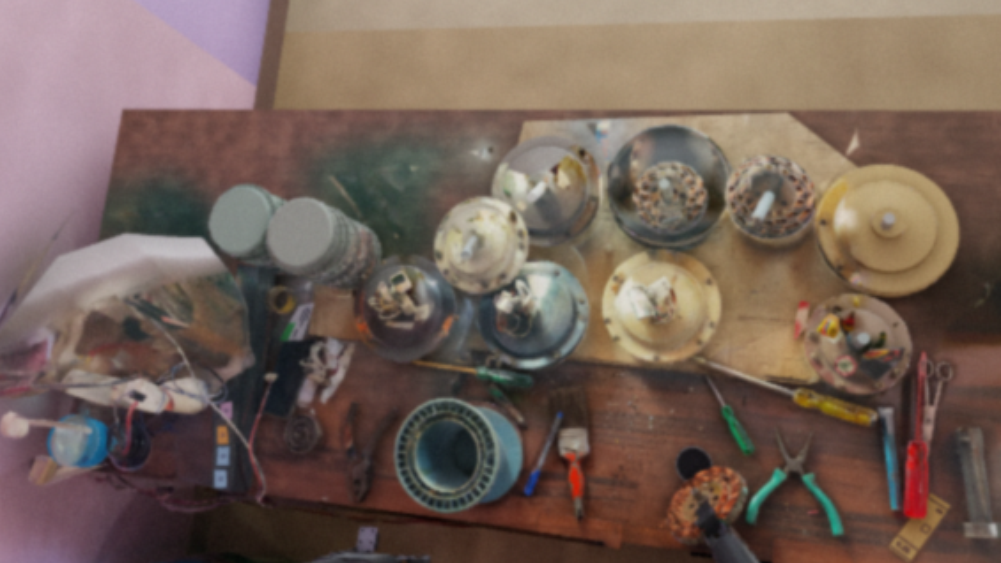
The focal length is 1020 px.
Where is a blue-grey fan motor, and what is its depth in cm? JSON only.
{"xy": [537, 331], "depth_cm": 160.6}
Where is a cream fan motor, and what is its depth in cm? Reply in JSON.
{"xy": [652, 316], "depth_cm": 155.2}
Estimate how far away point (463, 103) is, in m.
2.681
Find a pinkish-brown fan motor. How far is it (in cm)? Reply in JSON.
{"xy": [849, 362], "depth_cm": 146.2}
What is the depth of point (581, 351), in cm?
165.5
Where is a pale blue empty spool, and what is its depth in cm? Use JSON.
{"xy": [484, 447], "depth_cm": 149.1}
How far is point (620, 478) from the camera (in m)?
1.587
